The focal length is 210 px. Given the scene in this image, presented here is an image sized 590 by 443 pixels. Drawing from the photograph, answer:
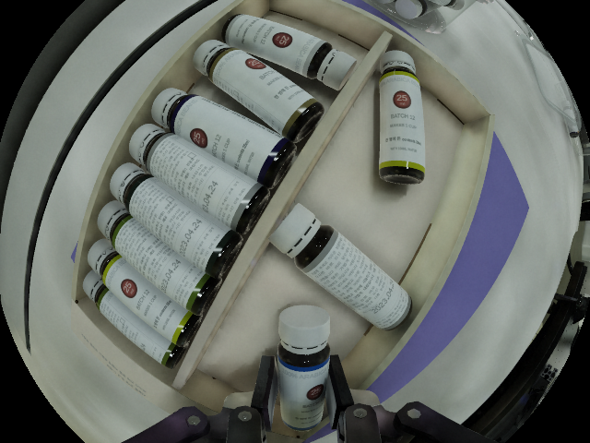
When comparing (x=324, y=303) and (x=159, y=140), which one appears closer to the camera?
(x=159, y=140)

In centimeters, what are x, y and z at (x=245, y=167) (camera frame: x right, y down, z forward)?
(-2.0, -2.2, 8.4)

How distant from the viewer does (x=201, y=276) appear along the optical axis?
0.09m

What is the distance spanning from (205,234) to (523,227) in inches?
10.27

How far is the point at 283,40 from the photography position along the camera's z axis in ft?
0.26

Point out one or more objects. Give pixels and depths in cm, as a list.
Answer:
- white vial [303,368]: 7.1 cm

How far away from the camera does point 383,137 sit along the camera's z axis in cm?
9.2

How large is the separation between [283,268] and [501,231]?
0.582 ft

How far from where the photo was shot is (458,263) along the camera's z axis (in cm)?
11.2

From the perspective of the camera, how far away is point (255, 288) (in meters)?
0.11

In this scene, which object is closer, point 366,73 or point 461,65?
point 366,73

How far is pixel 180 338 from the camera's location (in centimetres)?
8.1

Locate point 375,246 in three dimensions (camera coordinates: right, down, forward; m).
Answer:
(0.044, 0.014, 0.108)

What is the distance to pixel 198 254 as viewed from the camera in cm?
8.0

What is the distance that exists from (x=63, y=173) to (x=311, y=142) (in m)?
0.21

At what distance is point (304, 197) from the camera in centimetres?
10.5

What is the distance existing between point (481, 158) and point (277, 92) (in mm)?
116
